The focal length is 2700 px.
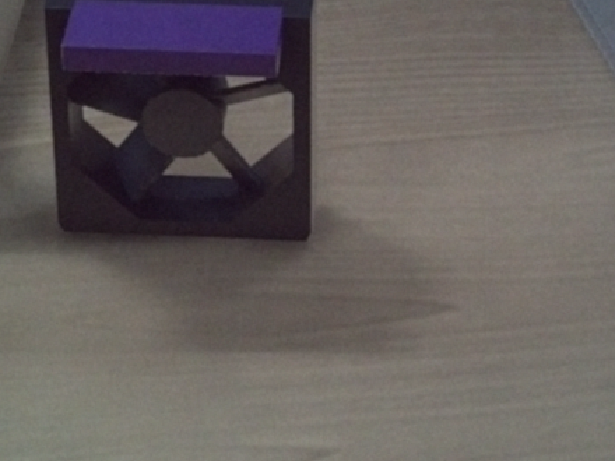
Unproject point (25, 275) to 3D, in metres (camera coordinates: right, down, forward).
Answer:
(-0.061, 0.010, 0.585)

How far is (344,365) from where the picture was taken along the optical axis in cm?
55.9

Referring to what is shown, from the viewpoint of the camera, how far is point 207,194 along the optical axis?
23.65 inches

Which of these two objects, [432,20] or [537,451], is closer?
[537,451]

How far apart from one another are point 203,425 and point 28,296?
0.058m

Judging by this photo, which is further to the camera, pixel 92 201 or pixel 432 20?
pixel 432 20

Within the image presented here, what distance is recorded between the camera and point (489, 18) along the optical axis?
67.4cm

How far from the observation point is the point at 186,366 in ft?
1.834

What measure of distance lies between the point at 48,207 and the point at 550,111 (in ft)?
0.401

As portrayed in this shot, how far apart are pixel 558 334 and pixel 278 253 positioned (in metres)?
0.066

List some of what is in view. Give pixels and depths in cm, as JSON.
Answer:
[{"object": "fan", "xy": [162, 71], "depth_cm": 55.3}]

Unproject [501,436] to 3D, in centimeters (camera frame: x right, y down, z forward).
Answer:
(3.9, 4.1, 54.0)

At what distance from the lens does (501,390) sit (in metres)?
0.552

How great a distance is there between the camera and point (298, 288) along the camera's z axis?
1.907 feet

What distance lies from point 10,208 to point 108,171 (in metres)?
0.027

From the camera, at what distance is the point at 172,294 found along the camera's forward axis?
580mm

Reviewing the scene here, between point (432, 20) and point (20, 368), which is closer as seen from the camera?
point (20, 368)

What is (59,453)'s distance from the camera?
0.536 metres
